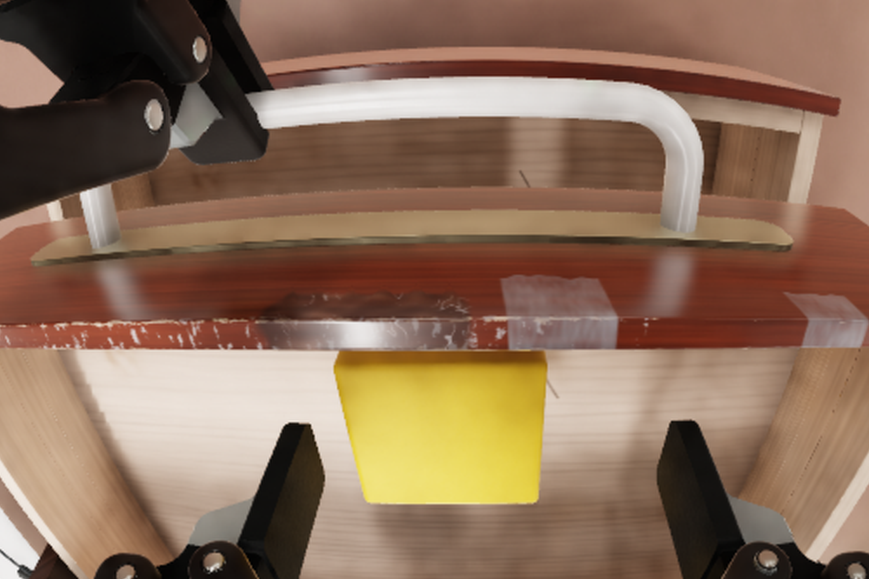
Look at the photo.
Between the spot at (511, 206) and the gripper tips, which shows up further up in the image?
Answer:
the spot at (511, 206)
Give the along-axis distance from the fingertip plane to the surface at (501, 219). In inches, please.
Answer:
approx. 0.7 in
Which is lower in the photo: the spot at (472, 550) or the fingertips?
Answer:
the spot at (472, 550)
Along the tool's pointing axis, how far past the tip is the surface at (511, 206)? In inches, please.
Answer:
approx. 1.4 in
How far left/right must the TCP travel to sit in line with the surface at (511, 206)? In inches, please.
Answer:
right: 0.2 in
